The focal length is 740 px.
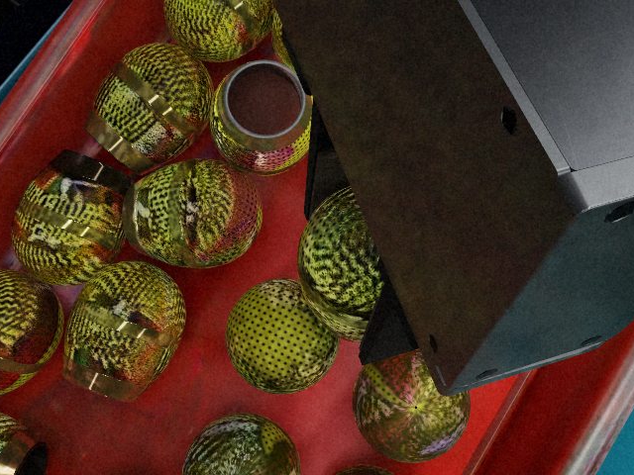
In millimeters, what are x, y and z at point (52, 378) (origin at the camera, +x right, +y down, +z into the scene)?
(-139, 74, 390)

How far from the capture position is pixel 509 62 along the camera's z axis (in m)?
0.110

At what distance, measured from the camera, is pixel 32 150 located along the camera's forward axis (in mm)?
359

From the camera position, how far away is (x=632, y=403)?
308 millimetres

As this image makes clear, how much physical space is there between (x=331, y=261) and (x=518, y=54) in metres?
0.146

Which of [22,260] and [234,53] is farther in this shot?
[234,53]

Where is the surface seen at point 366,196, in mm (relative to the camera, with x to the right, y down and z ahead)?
(12, -10, 185)

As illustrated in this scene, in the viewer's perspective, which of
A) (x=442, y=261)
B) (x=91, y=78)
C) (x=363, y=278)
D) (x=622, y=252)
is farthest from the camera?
(x=91, y=78)

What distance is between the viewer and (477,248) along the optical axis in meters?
0.130

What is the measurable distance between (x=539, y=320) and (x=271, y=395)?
26.2 cm

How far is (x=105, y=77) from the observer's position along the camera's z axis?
0.368m

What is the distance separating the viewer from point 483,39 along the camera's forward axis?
11.2cm

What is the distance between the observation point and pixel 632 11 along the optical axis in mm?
117

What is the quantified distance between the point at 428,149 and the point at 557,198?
0.137 ft

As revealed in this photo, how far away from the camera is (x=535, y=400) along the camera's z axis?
14.19 inches

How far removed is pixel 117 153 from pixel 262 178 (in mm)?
78

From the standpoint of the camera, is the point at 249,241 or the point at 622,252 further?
the point at 249,241
